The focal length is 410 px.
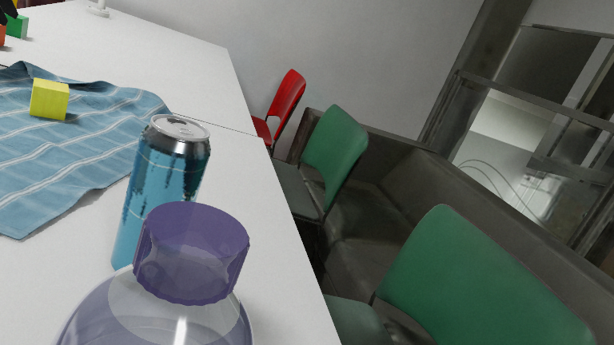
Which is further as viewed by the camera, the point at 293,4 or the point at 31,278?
the point at 293,4

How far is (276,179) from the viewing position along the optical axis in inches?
31.90

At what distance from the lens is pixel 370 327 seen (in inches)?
38.69

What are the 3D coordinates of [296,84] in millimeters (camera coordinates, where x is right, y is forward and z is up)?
(-57, 2166, 466)

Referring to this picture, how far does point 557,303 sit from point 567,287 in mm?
727

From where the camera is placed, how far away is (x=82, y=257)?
0.423 metres

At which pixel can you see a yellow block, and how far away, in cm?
[52, 100], 67.2 cm

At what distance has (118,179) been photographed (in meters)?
0.585

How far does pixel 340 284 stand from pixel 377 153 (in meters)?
0.961

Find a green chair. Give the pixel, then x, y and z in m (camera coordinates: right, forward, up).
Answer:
(338, 139), at (0.122, 1.582, 0.128)

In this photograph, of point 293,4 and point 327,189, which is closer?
point 327,189

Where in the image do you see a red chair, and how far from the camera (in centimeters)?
(293,93), 214.4 centimeters

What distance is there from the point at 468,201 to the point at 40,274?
163.8 centimetres

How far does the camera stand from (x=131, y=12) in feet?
7.363

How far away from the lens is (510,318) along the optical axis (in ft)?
2.408

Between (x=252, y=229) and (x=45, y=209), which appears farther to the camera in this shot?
(x=252, y=229)

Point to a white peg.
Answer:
(97, 11)

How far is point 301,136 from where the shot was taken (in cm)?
206.6

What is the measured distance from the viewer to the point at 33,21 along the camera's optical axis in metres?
1.263

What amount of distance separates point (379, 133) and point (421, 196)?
1.354ft

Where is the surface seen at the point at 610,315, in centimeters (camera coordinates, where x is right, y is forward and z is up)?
(85.2, 115.3, -40.1)
